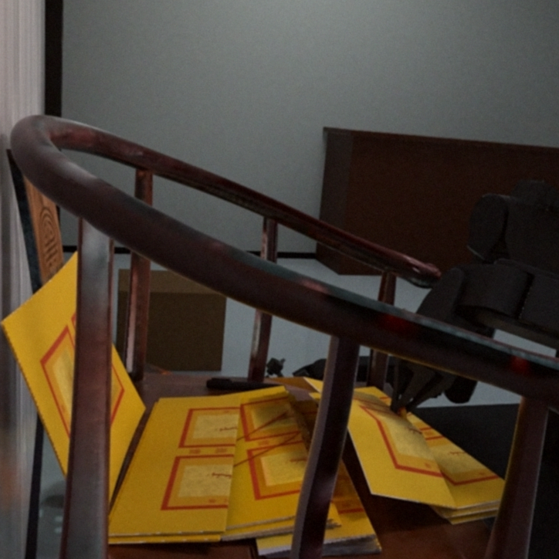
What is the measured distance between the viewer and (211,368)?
2419mm

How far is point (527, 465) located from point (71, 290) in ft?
1.764

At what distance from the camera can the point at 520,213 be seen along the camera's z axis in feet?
4.425

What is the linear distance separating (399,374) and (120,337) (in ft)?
5.146

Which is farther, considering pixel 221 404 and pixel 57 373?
pixel 221 404

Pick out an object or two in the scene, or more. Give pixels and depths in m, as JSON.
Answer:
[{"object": "yellow sheet", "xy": [374, 437], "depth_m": 0.804}]

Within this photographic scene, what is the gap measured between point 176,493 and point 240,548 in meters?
0.103

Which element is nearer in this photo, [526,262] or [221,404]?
[221,404]

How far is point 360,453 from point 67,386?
0.322 metres

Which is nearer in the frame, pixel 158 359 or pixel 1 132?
pixel 1 132

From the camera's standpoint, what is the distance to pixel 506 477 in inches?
25.53

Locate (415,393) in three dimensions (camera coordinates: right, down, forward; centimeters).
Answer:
(17.2, 14.5, 88.6)

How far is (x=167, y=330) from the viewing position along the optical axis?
235.2 centimetres

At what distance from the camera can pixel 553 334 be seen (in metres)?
0.808

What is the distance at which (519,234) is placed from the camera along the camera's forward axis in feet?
4.436

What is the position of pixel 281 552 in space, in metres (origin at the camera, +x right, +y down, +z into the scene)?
(0.002, 0.271, 0.693)

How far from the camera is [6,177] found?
0.787m

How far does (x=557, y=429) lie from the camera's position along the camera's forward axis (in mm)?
1420
